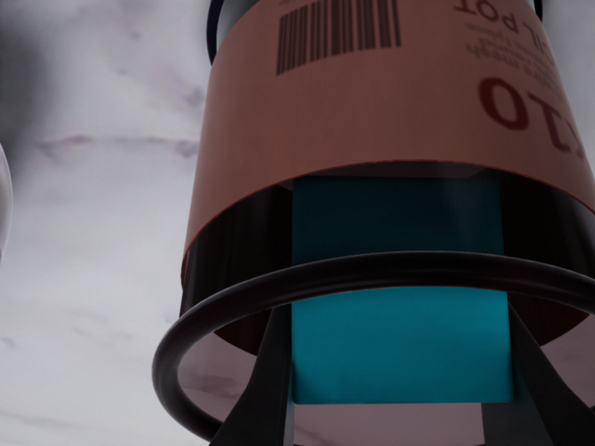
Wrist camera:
<question>Tell me the distance from the viewpoint to the point at (563, 291). Measure in millimeters. Just the number.</question>
<answer>93</answer>
<question>Which lies at a shorter distance from the camera: the point at (45, 154) or the point at (246, 48)?</question>
<answer>point at (246, 48)</answer>
<question>Roughly how far is the point at (563, 291) from the point at (223, 57) in the actual scene, in millimeters? Just the number.</question>
<answer>85</answer>
<question>Which is the more distant of the point at (106, 92) and the point at (430, 0)?</question>
<answer>point at (106, 92)</answer>
